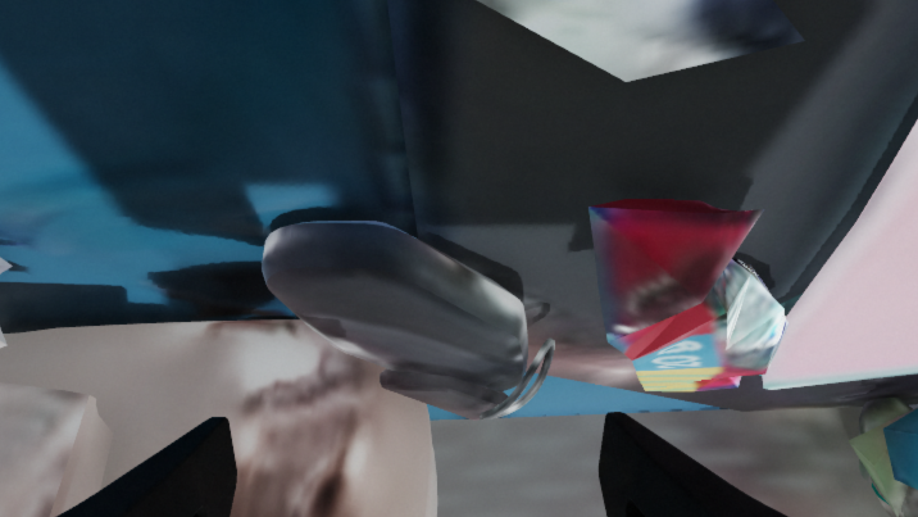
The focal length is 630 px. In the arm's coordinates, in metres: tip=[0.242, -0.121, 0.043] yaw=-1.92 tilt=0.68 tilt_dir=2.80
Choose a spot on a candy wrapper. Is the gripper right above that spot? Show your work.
Candy wrapper: pixel (667, 244)
Going straight down, the gripper lands at: (417, 265)
Offset right in the image ≈ 0.042 m
Offset up in the image ≈ 0.021 m
Image right, in the arm's axes = (cos(yaw), sin(yaw)) = (cos(-1.92), sin(-1.92)) = (-0.342, -0.940)
Image up, in the arm's axes = (-sin(yaw), cos(yaw)) = (0.940, -0.342)
Move = offset right × image right + offset up × image up = 0.042 × (-0.342, -0.940) + 0.021 × (0.940, -0.342) = (0.005, -0.047) m
New position = tip + move = (0.242, -0.121) + (0.005, -0.047) = (0.247, -0.168) m
Distance to move = √(0.005² + (-0.047)²) = 0.047 m
Lined up (within 0.02 m)? 0.047 ≥ 0.02, so no
